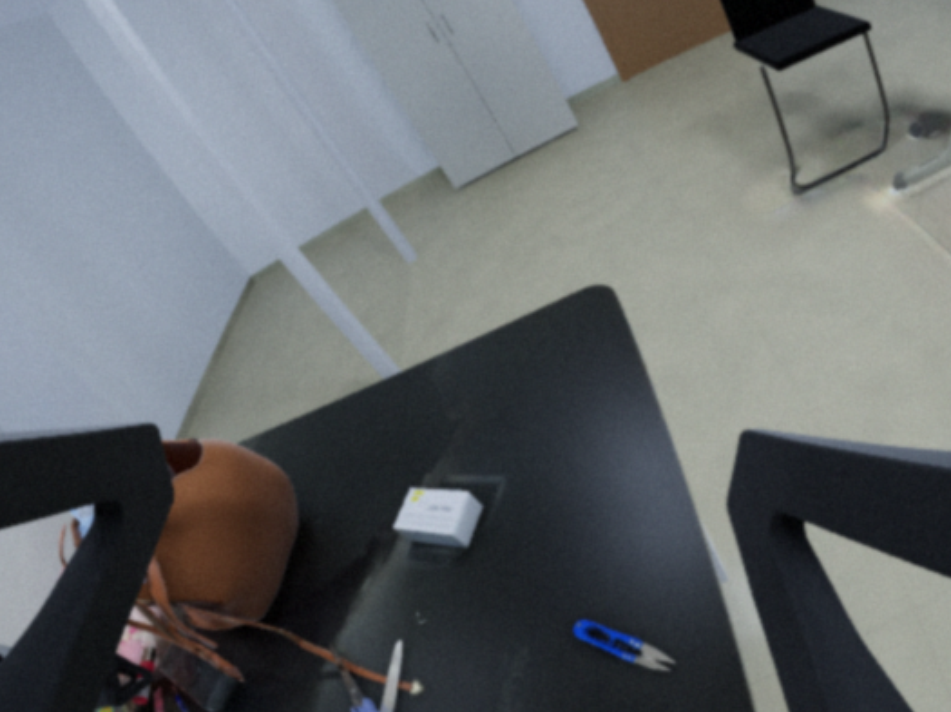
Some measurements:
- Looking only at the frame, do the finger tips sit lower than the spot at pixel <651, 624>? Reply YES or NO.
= NO.
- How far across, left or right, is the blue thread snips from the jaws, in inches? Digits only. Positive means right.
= 3.6
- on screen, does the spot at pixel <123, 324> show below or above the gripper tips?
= Above.
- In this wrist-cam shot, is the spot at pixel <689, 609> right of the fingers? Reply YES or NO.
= YES.
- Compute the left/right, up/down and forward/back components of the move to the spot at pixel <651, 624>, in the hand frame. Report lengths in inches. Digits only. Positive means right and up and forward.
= 5.7, -12.7, 10.3
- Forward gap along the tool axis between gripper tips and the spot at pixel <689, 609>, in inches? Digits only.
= 10.2
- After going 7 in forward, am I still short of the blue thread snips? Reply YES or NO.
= YES.
